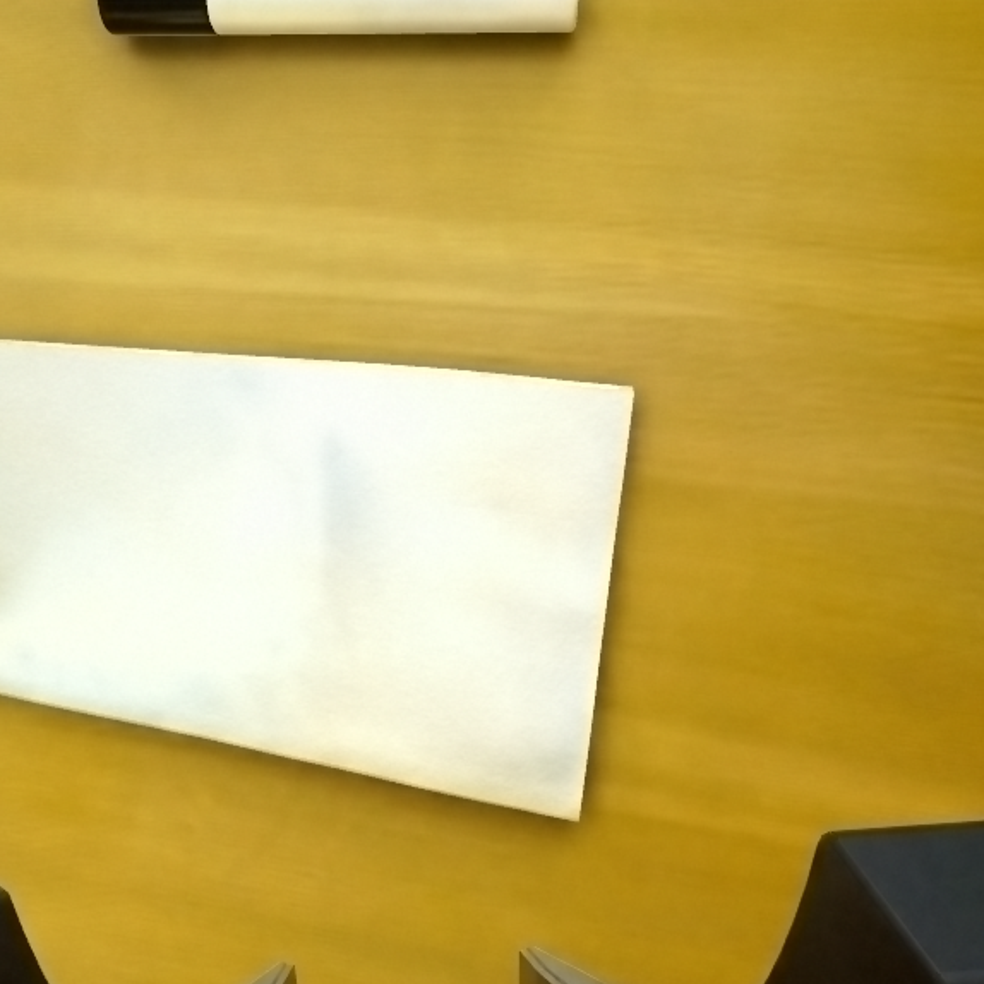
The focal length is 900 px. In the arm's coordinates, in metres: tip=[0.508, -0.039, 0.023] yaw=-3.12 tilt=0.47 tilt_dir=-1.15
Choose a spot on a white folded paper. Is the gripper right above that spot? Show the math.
White folded paper: pixel (388, 616)
Going straight down, the gripper lands at: (464, 782)
Offset right in the image ≈ -0.018 m
Offset up in the image ≈ 0.044 m
Image right, in the arm's axes = (cos(yaw), sin(yaw)) = (cos(-3.12), sin(-3.12)) = (-1.000, -0.022)
Image up, in the arm's axes = (-sin(yaw), cos(yaw)) = (0.022, -1.000)
Move = offset right × image right + offset up × image up = -0.018 × (-1.000, -0.022) + 0.044 × (0.022, -1.000) = (0.019, -0.044) m
New position = tip + move = (0.508, -0.039) + (0.019, -0.044) = (0.527, -0.083) m
Distance to move = √(0.019² + (-0.044)²) = 0.048 m
Lined up (within 0.02 m)? 0.048 ≥ 0.02, so no
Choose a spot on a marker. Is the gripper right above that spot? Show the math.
Marker: pixel (467, 4)
Going straight down, the gripper lands at: (464, 782)
Offset right in the image ≈ 0.017 m
Offset up in the image ≈ 0.212 m
Image right, in the arm's axes = (cos(yaw), sin(yaw)) = (cos(-3.12), sin(-3.12)) = (-1.000, -0.022)
Image up, in the arm's axes = (-sin(yaw), cos(yaw)) = (0.022, -1.000)
Move = offset right × image right + offset up × image up = 0.017 × (-1.000, -0.022) + 0.212 × (0.022, -1.000) = (-0.012, -0.212) m
New position = tip + move = (0.508, -0.039) + (-0.012, -0.212) = (0.496, -0.251) m
Distance to move = √((-0.012)² + (-0.212)²) = 0.212 m
Lined up (within 0.02 m)? 0.212 ≥ 0.02, so no
